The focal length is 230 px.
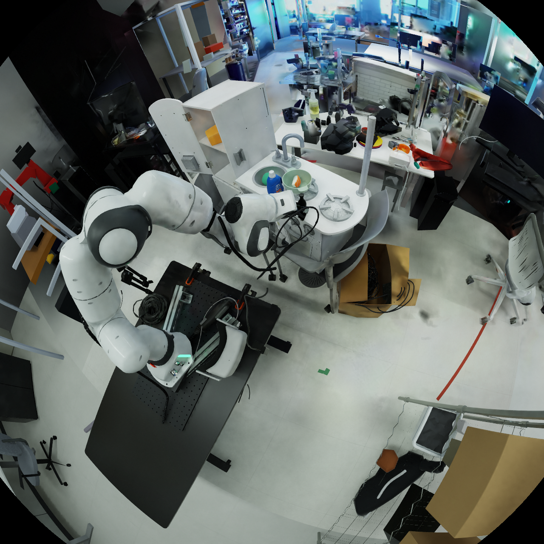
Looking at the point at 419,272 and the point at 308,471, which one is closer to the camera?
the point at 308,471

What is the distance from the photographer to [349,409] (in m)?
1.30

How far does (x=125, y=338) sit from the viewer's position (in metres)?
0.47

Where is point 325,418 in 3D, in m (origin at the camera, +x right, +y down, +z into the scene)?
(0.348, 0.955, 1.301)

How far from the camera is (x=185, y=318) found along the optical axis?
932 millimetres

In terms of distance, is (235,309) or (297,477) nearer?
(235,309)

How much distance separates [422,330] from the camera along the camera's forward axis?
56.02 inches

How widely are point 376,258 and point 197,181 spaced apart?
1.29 m

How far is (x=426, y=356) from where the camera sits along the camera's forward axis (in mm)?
1340

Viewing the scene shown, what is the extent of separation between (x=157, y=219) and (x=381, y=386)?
1580 mm

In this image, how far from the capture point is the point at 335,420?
50.52 inches

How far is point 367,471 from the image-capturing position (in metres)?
1.07

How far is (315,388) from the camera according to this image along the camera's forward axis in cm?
139.8

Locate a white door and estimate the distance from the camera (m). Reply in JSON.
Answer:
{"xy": [168, 120], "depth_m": 0.926}

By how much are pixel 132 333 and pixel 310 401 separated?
1.26 m

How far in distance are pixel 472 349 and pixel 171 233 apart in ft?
9.35

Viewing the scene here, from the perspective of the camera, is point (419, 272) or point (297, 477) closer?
point (297, 477)

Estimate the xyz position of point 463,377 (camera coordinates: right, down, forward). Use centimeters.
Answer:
(140.9, 77.6, 120.3)
